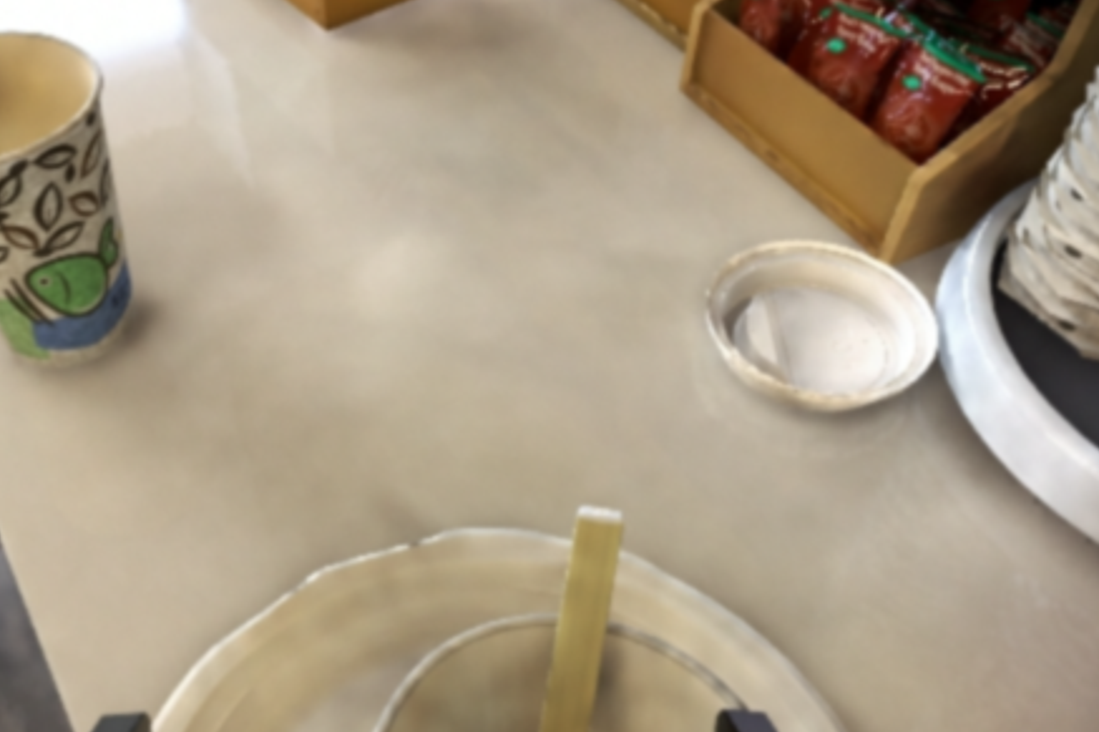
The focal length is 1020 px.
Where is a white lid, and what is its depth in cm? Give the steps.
Location: (790, 345)
Edges: (709, 327), (937, 327)
Apparent size = 937 - 709 = 228 px
Actual size ≈ 9.2 cm
Distance = focal length * actual size / apparent size = 1020 * 9.2 / 228 = 41.2 cm
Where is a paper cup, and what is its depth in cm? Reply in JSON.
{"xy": [6, 162], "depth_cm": 34.6}
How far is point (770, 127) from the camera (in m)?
0.510
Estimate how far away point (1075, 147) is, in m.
0.385
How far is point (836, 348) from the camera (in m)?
0.436
